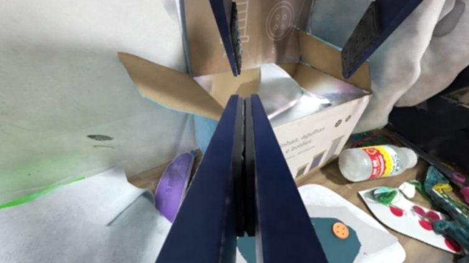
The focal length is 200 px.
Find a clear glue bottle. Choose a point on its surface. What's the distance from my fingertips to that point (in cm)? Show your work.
Where the fingertips would meet: pixel (245, 121), depth ~ 9.2 cm
Clear glue bottle: pixel (362, 169), depth ~ 20.6 cm
Ahead = object depth - fingertip depth = 20.6 - 9.2 = 11.4 cm
Right of the fingertips ~ 12.2 cm
Down from the fingertips ~ 4.3 cm
Straight-line distance = sqrt(ahead**2 + right**2 + down**2) = sqrt(11.4**2 + 12.2**2 + 4.3**2) = 17.2 cm
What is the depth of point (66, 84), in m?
0.159
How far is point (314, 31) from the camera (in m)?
0.246
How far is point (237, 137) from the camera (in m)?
0.050
